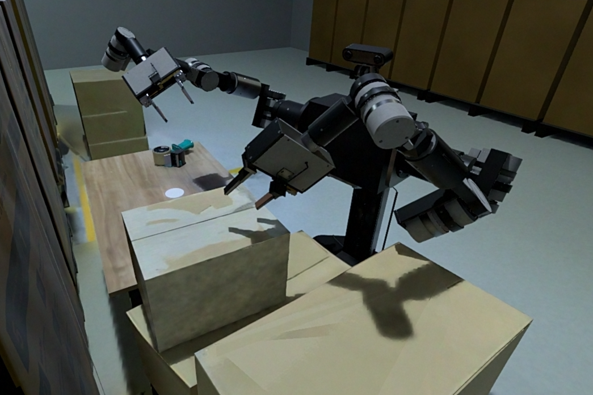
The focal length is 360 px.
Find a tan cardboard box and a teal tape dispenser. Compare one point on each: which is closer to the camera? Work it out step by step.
Tan cardboard box: at (200, 259), depth ≈ 63.3 cm
Teal tape dispenser: at (172, 160), depth ≈ 167.0 cm
Depths: 63.3 < 167.0
Closer: tan cardboard box
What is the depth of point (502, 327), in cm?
59.2
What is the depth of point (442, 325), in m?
0.60
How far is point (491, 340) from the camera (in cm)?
57.1
